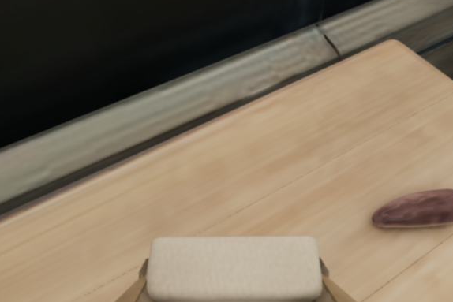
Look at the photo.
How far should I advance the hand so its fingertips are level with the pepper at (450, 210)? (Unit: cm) 21.9 centimeters.
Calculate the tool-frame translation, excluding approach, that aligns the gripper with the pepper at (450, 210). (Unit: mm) Move the gripper 252 millimeters right and 49 millimeters down.
